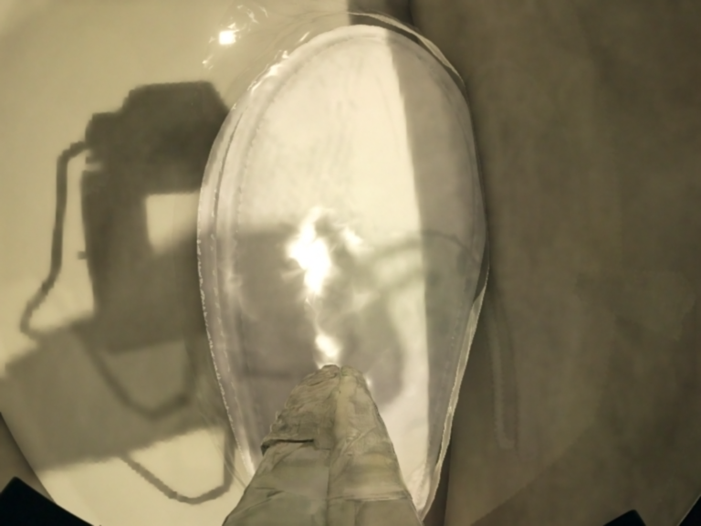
> The spot at pixel [517, 293] is how far from the camera in millimetres?
116 mm
> Can you tell how far the spot at pixel [608, 243] is from the camera in millimetres?
75 mm
> Relative to the camera, is the spot at pixel [496, 496] nearer than the spot at pixel [41, 179]?
No
> Find the depth of the spot at pixel [486, 103]. Use millimetres.
110 mm
> How far is the spot at pixel [493, 304] from me, looking through this camera in millimetres?
131 mm
